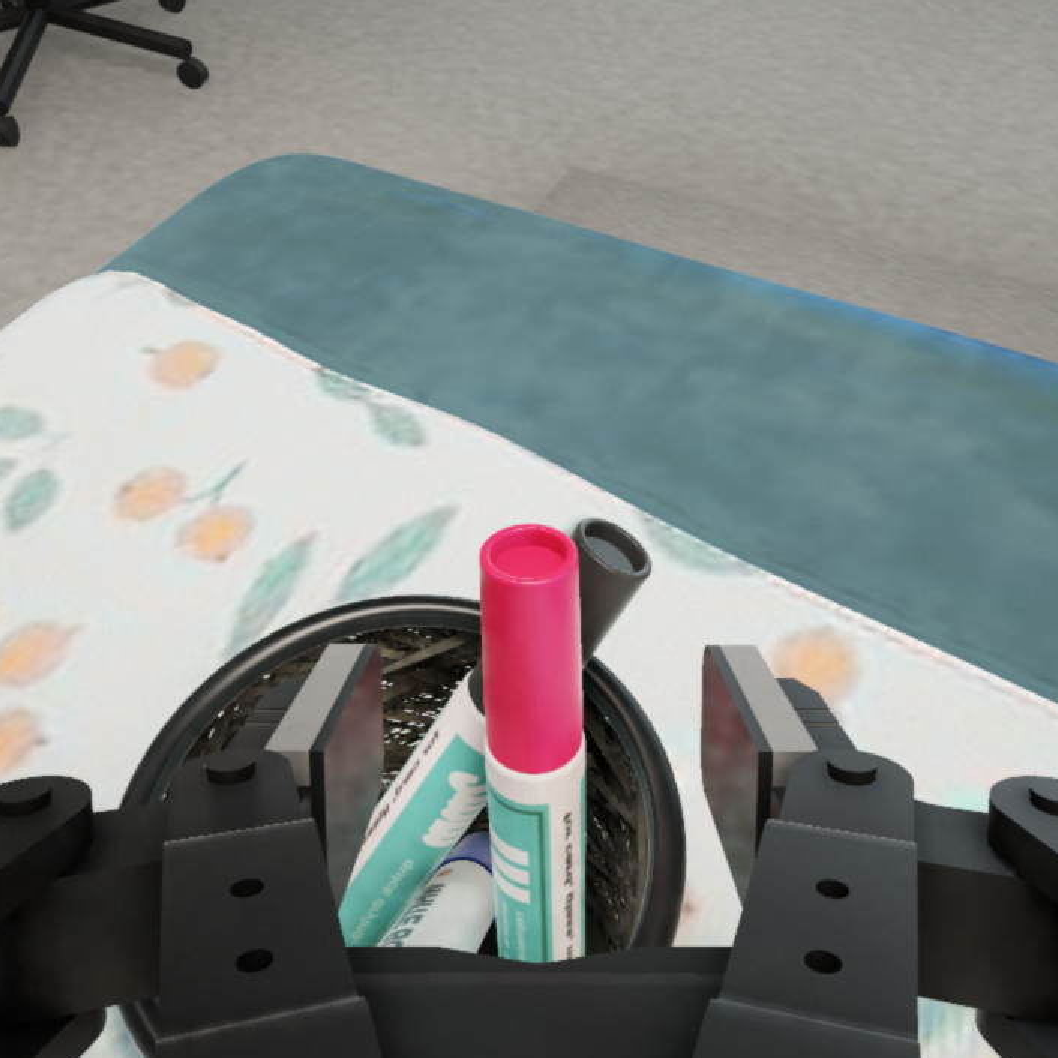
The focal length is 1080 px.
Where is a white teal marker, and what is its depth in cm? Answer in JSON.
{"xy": [530, 880], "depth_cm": 17.8}
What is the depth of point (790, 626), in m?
0.310
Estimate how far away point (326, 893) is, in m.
0.080
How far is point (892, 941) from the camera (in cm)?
7.4
